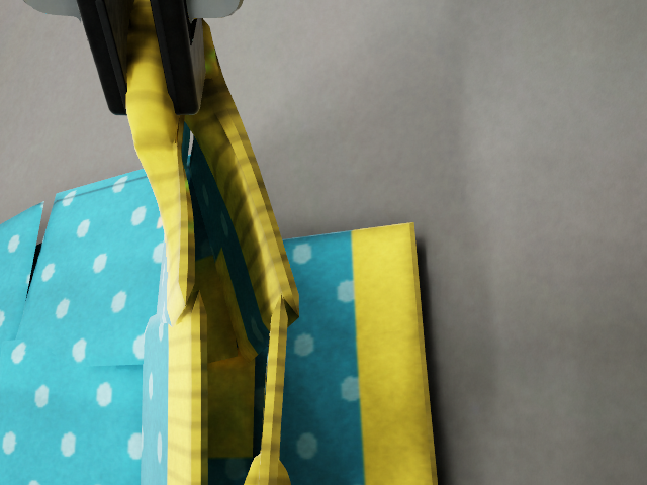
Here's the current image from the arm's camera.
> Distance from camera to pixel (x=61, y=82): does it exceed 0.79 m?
No
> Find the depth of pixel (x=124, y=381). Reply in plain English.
I'd say 0.243 m.
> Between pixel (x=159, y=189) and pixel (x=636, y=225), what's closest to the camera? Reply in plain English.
The closer one is pixel (x=159, y=189).
